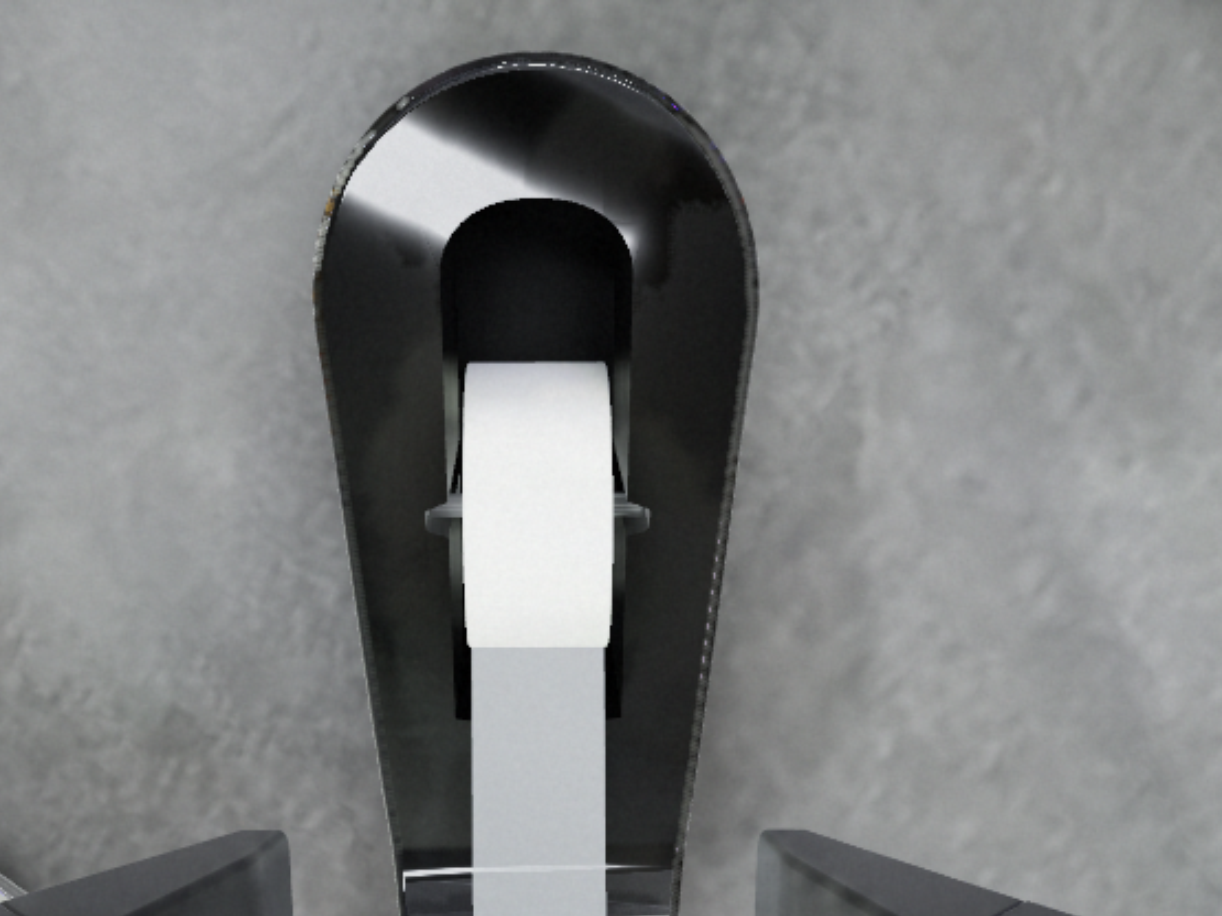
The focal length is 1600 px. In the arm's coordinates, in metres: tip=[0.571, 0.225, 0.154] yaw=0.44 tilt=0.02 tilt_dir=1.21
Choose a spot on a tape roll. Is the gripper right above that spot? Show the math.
Tape roll: pixel (522, 459)
Spot straight below the gripper: (525, 592)
Error right in the picture ≈ -0.001 m
Error up in the picture ≈ 0.017 m
Picture right, in the arm's axes = (cos(yaw), sin(yaw)) = (cos(0.44), sin(0.44)) = (0.905, 0.426)
Picture up, in the arm's axes = (-sin(yaw), cos(yaw)) = (-0.426, 0.905)
Move = error right × picture right + error up × picture up = -0.001 × (0.905, 0.426) + 0.017 × (-0.426, 0.905) = (-0.008, 0.015) m
Goal = tip + move = (0.571, 0.225) + (-0.008, 0.015) = (0.563, 0.240) m
Length of the move = √((-0.008)² + 0.015²) = 0.017 m
Lined up (within 0.02 m)? 0.017 < 0.02, so yes
